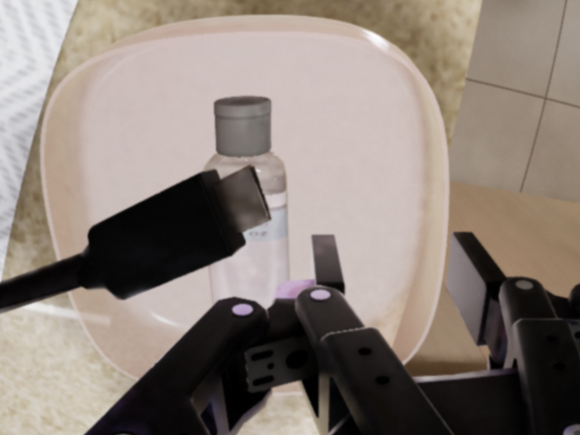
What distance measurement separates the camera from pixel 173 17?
7.77 inches

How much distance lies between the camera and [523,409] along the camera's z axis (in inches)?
3.33

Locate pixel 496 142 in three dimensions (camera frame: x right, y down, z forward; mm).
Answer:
(467, -166, 1087)

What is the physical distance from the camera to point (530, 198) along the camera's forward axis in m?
1.01

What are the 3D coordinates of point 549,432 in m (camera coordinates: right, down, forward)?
(0.041, 0.035, 0.069)

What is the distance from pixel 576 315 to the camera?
0.12 metres

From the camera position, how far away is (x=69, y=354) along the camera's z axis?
0.26 meters

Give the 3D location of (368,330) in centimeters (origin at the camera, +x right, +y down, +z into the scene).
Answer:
(1.5, 2.2, 9.8)

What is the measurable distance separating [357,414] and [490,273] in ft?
0.23

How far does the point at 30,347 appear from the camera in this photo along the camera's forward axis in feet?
0.85

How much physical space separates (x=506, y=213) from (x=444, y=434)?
0.89 m

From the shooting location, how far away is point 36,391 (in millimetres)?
272

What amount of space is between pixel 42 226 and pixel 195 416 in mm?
184

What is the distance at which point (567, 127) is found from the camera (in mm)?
1076

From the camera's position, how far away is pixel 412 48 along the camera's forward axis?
0.20 m
